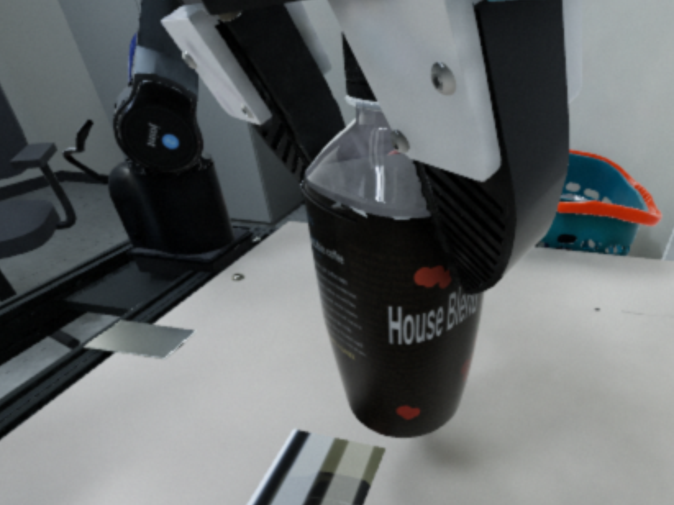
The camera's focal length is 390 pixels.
the point at (195, 463) depth from viewpoint	24.2 centimeters
the point at (610, 384) vs the point at (127, 117) farther	the point at (127, 117)
depth order the point at (605, 279) vs the point at (400, 259) - farther	the point at (605, 279)
the point at (550, 366) to the point at (589, 418) depth separation	4.8 centimeters
true distance the point at (550, 366) to the point at (127, 117)	39.3 centimeters
